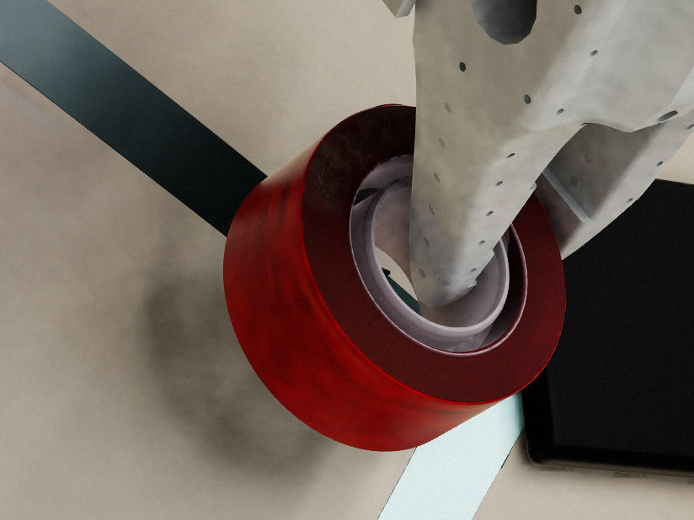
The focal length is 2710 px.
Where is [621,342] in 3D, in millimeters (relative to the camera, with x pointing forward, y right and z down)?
(528, 53, 16)

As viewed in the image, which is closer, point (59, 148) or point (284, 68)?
point (59, 148)

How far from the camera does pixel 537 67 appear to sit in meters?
0.40

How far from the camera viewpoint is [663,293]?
538 mm

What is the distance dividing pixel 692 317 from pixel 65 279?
0.13m

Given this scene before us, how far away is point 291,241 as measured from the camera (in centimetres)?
44.5

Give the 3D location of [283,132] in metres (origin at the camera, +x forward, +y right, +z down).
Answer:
(0.516, -0.012, -0.024)

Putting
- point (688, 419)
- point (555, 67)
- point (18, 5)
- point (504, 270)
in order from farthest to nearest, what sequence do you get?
point (688, 419) > point (18, 5) > point (504, 270) > point (555, 67)

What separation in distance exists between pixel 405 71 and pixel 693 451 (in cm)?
9.3

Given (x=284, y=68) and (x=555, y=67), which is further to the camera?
(x=284, y=68)

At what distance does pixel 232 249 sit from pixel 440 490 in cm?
7.2

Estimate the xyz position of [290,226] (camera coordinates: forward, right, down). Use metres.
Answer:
(0.446, -0.009, -0.005)

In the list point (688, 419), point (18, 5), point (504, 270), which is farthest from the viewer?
point (688, 419)

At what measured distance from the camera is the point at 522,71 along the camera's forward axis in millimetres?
406

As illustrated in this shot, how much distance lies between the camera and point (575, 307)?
0.53 meters

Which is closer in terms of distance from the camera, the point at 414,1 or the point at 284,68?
the point at 414,1

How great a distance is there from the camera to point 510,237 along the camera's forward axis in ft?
1.54

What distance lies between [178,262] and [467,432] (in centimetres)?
6.5

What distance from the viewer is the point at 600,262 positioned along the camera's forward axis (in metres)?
0.53

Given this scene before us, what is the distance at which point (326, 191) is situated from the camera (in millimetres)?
450

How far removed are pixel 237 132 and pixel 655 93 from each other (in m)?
0.12

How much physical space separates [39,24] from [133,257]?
47 millimetres

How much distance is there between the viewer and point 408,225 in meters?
0.48
